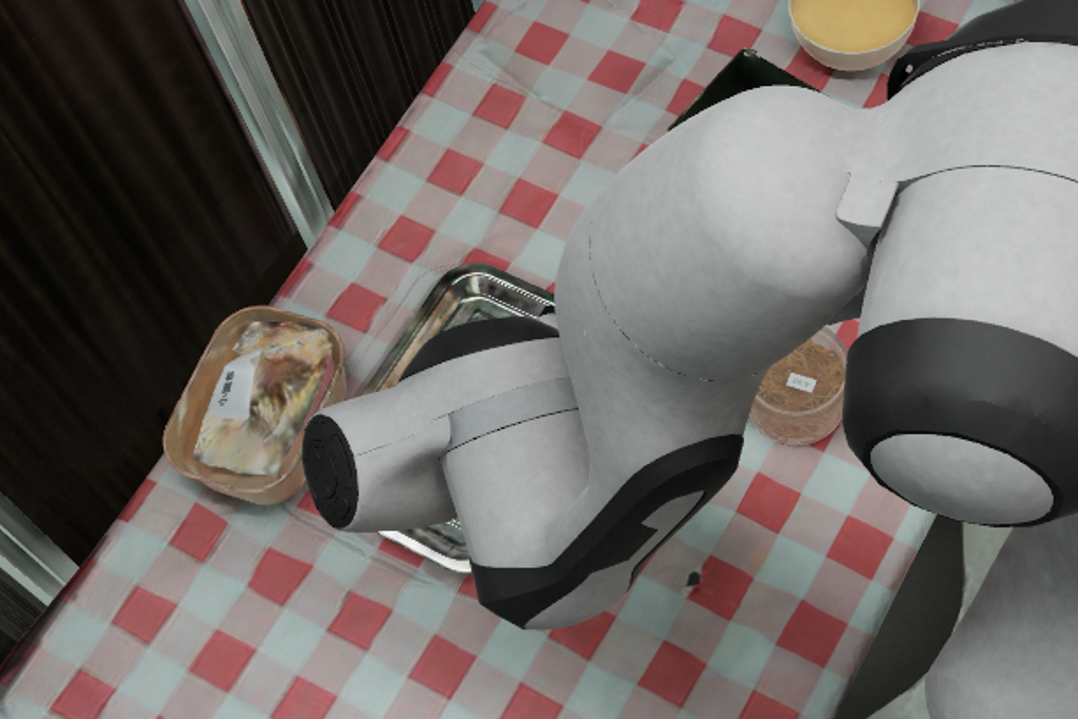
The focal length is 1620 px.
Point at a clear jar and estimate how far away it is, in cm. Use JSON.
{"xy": [822, 426], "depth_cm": 129.5}
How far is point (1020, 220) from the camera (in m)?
0.573
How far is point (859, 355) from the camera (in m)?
0.593
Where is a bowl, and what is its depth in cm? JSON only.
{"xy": [867, 58], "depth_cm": 143.1}
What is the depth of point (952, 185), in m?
0.593
